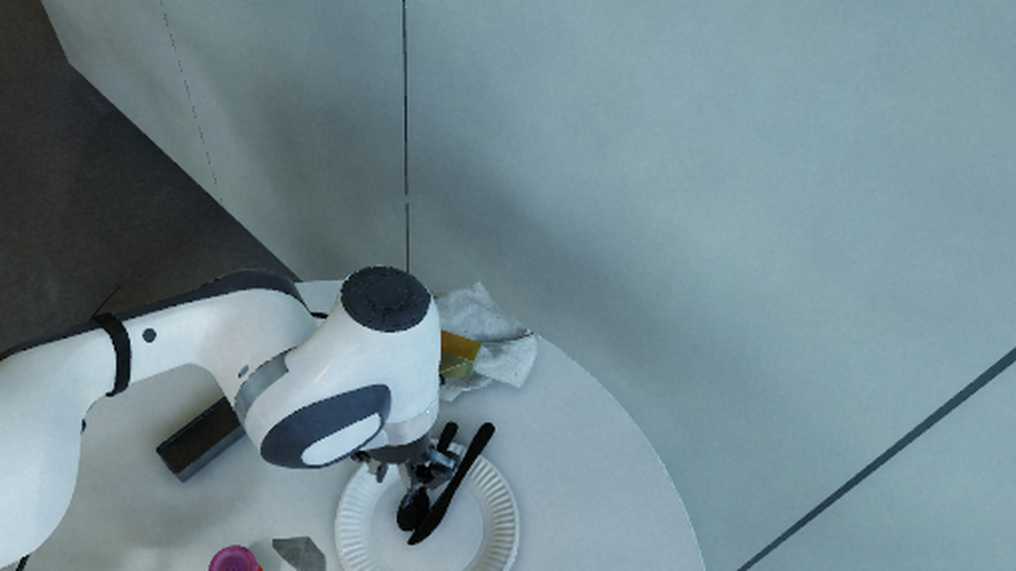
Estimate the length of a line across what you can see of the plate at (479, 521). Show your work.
Actual size ≈ 22.1 cm
Edges: (337, 545), (518, 532)
Size in pixels = √((518 − 337)² + (545 − 532)²) = 181 px
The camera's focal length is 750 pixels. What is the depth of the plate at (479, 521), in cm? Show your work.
Distance from the camera = focal length × actual size / size in pixels = 750 × 22.1 / 181 = 91.6 cm
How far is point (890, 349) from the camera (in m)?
0.928
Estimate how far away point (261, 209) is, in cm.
239.1
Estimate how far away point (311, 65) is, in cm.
160.3
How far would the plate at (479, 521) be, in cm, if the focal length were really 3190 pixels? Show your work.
Distance from the camera = focal length × actual size / size in pixels = 3190 × 22.1 / 181 = 389.5 cm
